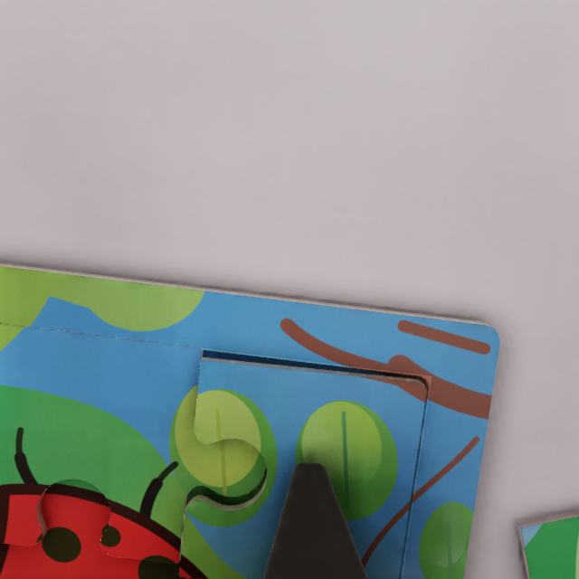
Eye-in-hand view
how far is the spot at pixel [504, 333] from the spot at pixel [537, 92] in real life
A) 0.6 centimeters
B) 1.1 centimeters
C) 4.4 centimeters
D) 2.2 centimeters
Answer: C)
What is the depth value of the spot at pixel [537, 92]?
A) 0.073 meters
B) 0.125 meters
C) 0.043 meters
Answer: B)
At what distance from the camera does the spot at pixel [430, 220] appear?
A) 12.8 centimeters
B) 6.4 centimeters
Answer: A)
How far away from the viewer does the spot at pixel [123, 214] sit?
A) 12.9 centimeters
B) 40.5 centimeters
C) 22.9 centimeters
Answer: A)
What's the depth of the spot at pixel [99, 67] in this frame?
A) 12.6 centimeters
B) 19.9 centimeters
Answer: A)
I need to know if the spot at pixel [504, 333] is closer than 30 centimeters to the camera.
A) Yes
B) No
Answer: A)
